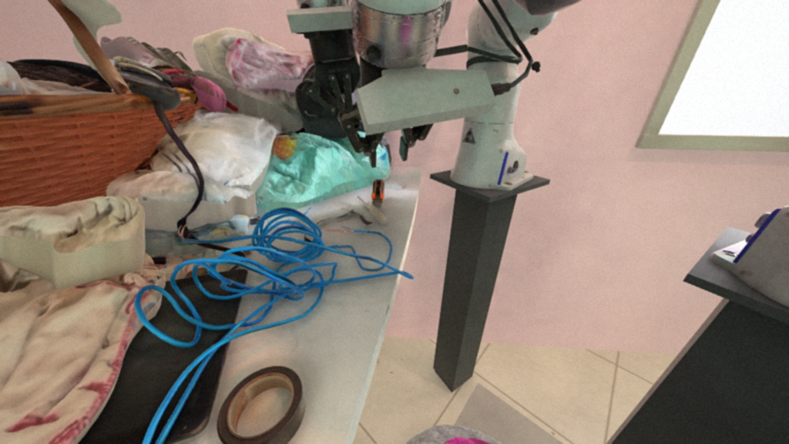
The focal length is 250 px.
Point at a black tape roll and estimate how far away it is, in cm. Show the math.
Location: (291, 417)
Edges: (222, 404), (305, 404)
Size in the image = 305 - 222 = 83 px
Real size ≈ 5.7 cm
Distance = focal length * real size / size in the image = 250 * 5.7 / 83 = 17.2 cm
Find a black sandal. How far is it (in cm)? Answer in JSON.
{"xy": [159, 92], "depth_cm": 34.5}
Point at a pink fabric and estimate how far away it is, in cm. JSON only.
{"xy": [250, 59], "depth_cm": 50.2}
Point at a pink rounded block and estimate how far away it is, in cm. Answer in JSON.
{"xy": [206, 90], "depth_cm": 44.5}
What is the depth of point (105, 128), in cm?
31.5
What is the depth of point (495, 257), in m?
0.753
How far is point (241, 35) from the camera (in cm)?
50.9
